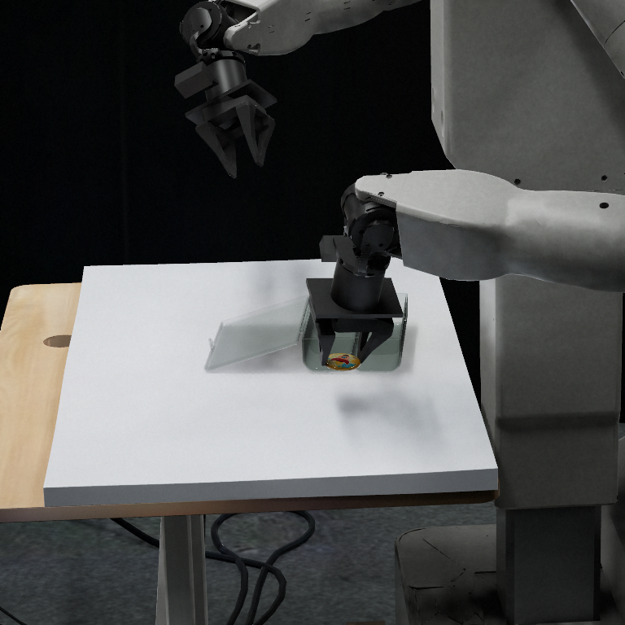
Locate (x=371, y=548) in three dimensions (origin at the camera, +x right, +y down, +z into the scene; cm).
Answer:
(9.8, 39.2, 377.5)

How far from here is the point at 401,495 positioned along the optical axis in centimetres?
248.8

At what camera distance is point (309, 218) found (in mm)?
4100

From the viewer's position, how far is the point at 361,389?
2731 mm

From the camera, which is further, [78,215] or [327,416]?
[78,215]

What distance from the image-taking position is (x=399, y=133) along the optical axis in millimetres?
4060

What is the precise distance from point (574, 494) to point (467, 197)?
548 millimetres

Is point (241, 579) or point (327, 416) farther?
point (241, 579)

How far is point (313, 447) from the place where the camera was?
2.559 m

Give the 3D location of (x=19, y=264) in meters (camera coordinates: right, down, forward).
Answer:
(-0.516, -0.084, 4.008)

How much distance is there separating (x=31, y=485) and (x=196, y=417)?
227 millimetres

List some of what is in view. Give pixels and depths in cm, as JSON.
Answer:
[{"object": "yellow round cartoon badge", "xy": [340, 358], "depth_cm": 268.6}, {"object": "clear divided box", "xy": [286, 325], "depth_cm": 286.4}]

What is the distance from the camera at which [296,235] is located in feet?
13.507

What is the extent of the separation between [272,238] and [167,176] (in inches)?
8.68

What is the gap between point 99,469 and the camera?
99.05 inches

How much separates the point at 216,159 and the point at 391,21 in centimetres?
39.4

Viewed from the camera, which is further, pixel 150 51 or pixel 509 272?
pixel 150 51

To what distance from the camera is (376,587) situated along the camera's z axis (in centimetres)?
363.4
